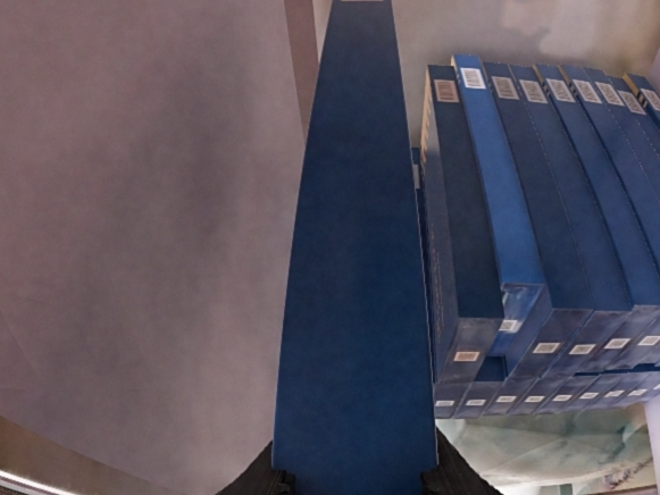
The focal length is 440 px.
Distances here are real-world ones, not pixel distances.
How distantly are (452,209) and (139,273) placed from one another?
19.6cm

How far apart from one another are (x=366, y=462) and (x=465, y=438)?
2.608 ft

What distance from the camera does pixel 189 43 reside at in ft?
0.615

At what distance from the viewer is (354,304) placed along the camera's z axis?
8.0 centimetres

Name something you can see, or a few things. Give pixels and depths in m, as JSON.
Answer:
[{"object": "blue box", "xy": [369, 340], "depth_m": 0.075}, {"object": "stacked carton", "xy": [599, 118], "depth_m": 0.313}]

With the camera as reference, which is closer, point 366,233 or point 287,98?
point 366,233

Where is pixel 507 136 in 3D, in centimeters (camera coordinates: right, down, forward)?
(13.2, -8.8, 31.2)

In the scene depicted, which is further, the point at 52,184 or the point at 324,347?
the point at 52,184

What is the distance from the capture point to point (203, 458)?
0.197m

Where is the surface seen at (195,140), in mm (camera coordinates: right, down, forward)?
(-65, -53, 204)

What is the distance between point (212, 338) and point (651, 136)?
38.0 centimetres

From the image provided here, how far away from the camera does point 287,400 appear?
0.069 metres

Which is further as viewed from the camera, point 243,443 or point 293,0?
point 293,0

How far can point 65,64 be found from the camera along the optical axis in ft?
0.347

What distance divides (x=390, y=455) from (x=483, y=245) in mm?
213

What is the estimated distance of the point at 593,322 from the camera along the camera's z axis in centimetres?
22.2

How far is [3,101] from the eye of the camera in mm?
84

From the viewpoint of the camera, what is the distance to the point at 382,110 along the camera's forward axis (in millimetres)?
118
